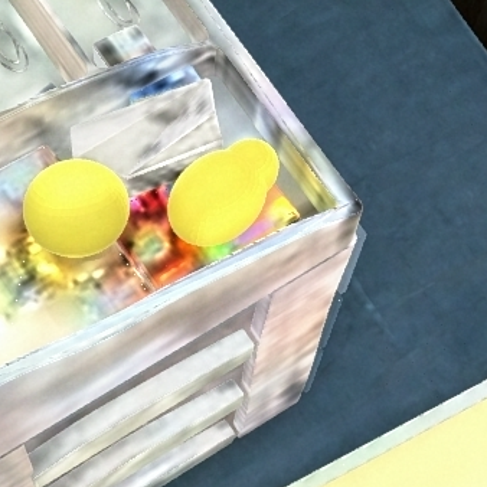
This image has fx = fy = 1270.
Taking depth into account, the yellow ball @ (65, 200) and the yellow toy @ (238, 193) are 5.3cm apart.
The actual length of the yellow toy @ (238, 193) is close to 4.2cm.
Measured across, the yellow toy @ (238, 193) comes to 2.6cm.
The camera is separated from the yellow ball @ (65, 200) by 39.2cm.
From the image, the width of the yellow ball @ (65, 200) is estimated at 3.3cm.
Seen from the camera, the yellow toy @ (238, 193) lies at a depth of 40.3cm.
